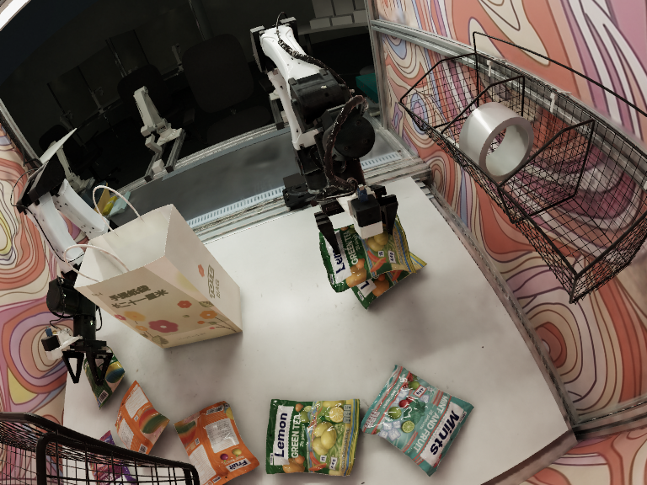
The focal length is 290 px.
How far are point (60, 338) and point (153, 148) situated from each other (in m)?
0.902

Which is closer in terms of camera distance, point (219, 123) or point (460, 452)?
point (460, 452)

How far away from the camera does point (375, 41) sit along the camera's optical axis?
2.322ft

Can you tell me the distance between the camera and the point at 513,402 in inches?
14.31

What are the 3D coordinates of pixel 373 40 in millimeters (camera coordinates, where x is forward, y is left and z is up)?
(707, -146, 589)

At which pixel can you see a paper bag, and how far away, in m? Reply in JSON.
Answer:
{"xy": [189, 306], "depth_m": 0.451}

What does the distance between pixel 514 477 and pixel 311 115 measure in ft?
2.170

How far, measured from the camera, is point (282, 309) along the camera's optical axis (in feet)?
1.896

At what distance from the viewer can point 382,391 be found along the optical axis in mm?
425

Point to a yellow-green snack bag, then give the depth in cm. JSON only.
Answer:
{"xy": [312, 436], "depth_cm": 37.3}

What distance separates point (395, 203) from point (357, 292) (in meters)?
0.199

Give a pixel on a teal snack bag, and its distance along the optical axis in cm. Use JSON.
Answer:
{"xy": [428, 415], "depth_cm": 35.9}

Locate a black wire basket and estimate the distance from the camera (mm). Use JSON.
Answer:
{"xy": [77, 438], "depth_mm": 54}

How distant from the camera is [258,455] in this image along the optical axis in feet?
1.299

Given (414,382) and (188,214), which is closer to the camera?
(414,382)

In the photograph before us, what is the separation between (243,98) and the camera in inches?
78.05

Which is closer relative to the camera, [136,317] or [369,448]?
[369,448]

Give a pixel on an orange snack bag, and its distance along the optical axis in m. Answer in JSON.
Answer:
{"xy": [145, 426], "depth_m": 0.408}

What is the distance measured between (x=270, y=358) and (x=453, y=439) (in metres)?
0.352

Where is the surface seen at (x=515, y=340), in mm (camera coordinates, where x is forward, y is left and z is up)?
(430, -348, -177)

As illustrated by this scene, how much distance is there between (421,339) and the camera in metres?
0.480

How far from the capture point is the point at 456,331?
47.3 centimetres
